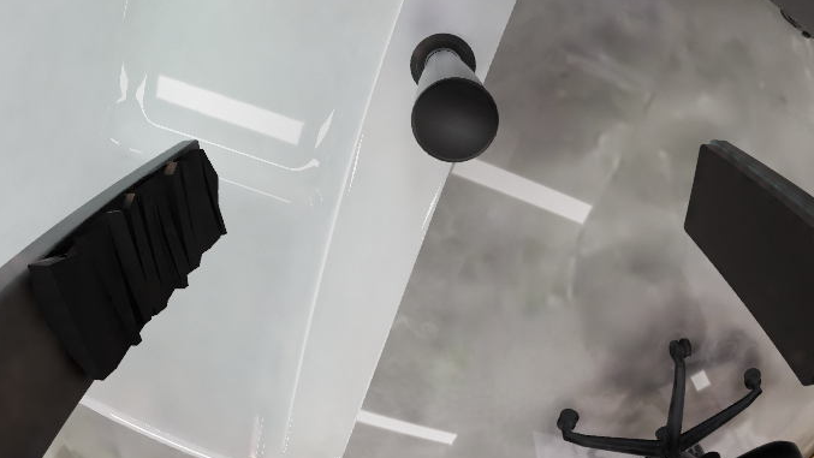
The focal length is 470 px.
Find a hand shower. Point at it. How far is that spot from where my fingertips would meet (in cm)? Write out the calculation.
Where the fingertips would meet: pixel (454, 183), depth ≈ 8.7 cm
Hand shower: pixel (441, 123), depth ≈ 14.7 cm
Forward = object depth - fingertip depth = 14.7 - 8.7 = 6.0 cm
Right of the fingertips ≈ -0.3 cm
Down from the fingertips ≈ -2.5 cm
Straight-line distance = √(forward² + right² + down²) = √(6.0² + (-0.3)² + (-2.5)²) = 6.5 cm
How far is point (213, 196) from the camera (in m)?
0.086
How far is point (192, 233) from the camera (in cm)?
7.8
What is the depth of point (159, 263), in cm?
6.7
